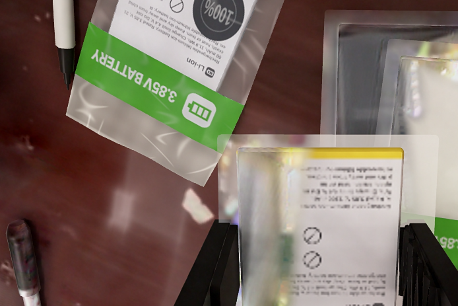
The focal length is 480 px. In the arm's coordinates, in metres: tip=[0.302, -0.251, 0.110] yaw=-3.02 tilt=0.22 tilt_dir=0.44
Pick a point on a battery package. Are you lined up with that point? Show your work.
Battery package: at (173, 4)
Going straight down, the gripper lands at: (340, 185)
Offset right in the picture ≈ -0.087 m
Offset up in the picture ≈ 0.091 m
Picture right, in the arm's axes = (cos(yaw), sin(yaw)) = (cos(-3.02), sin(-3.02)) = (-0.993, -0.121)
Picture up, in the arm's axes = (-sin(yaw), cos(yaw)) = (0.121, -0.993)
Move = offset right × picture right + offset up × picture up = -0.087 × (-0.993, -0.121) + 0.091 × (0.121, -0.993) = (0.097, -0.080) m
Target = tip + move = (0.302, -0.251) + (0.097, -0.080) = (0.399, -0.331) m
Length of the move = √(0.097² + (-0.080)²) = 0.126 m
Lined up (within 0.02 m)? 0.126 ≥ 0.02, so no
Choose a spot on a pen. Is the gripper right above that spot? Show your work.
Pen: at (26, 280)
Going straight down, the gripper lands at: (340, 185)
Offset right in the picture ≈ -0.204 m
Offset up in the picture ≈ -0.085 m
Picture right, in the arm's axes = (cos(yaw), sin(yaw)) = (cos(-3.02), sin(-3.02)) = (-0.993, -0.121)
Picture up, in the arm's axes = (-sin(yaw), cos(yaw)) = (0.121, -0.993)
Move = offset right × picture right + offset up × picture up = -0.204 × (-0.993, -0.121) + (-0.085) × (0.121, -0.993) = (0.192, 0.109) m
Target = tip + move = (0.302, -0.251) + (0.192, 0.109) = (0.494, -0.142) m
Length of the move = √(0.192² + 0.109²) = 0.221 m
Lined up (within 0.02 m)? 0.221 ≥ 0.02, so no
